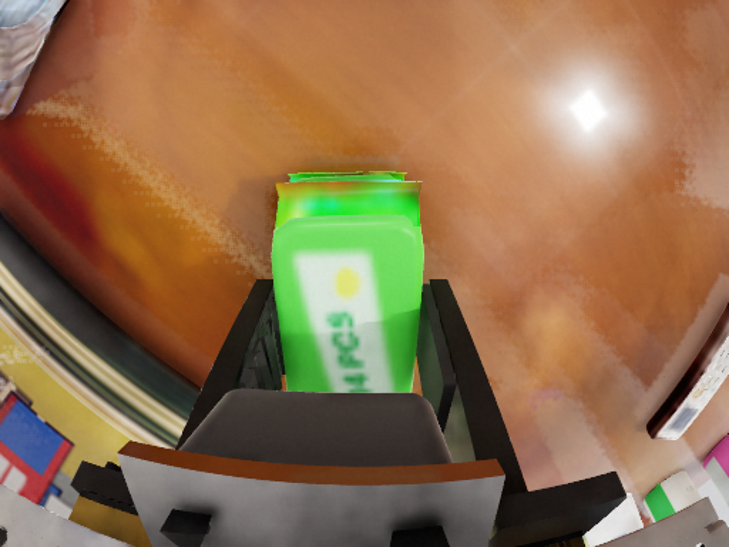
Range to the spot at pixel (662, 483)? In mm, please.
264 millimeters.
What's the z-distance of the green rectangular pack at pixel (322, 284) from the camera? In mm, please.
104 millimeters.
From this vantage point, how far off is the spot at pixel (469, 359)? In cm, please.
8.6 centimeters.
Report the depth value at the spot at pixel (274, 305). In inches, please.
4.2 inches.
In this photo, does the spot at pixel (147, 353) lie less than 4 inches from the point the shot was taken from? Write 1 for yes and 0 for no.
0
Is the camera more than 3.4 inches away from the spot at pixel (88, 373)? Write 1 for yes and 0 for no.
1
